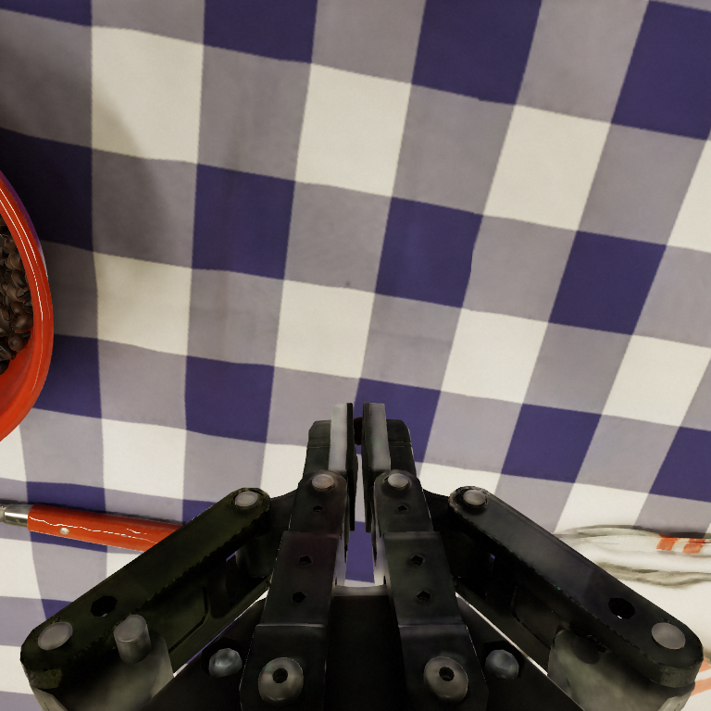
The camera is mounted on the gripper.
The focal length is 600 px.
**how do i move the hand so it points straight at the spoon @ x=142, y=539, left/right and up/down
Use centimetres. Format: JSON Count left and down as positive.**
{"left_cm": 11.4, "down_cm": 12.1}

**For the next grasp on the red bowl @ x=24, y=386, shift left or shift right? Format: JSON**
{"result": "left"}

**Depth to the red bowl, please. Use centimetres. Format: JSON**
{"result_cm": 22.5}

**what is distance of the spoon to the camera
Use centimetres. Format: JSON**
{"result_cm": 31.6}

